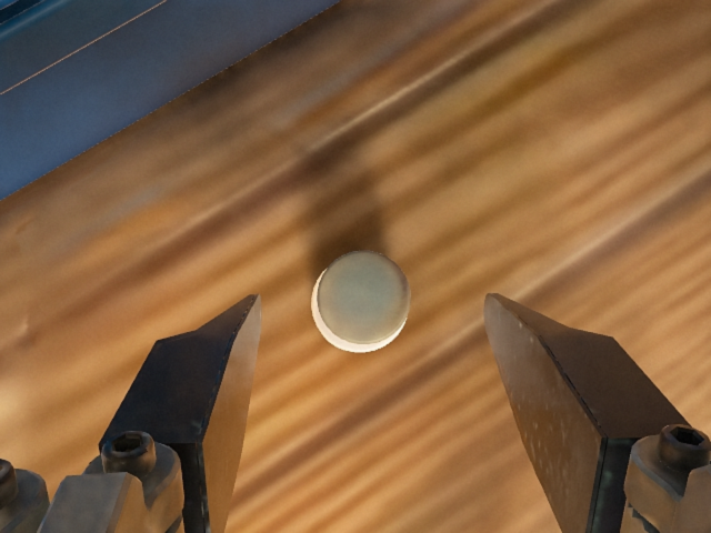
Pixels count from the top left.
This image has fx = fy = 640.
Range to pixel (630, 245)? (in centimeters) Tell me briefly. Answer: Roughly 19.0 cm from the viewpoint.
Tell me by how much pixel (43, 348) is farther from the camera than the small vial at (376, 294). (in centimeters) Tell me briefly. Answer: 4.7 cm more distance.
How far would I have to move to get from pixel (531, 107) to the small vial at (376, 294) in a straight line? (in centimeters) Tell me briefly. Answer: About 9.5 cm apart.
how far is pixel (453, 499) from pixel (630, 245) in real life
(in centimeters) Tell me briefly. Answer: Best guess: 9.0 cm.
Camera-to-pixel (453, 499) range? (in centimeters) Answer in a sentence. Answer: It's roughly 17.9 cm from the lens.
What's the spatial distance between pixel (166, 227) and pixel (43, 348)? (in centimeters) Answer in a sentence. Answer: The distance is about 4.8 cm.
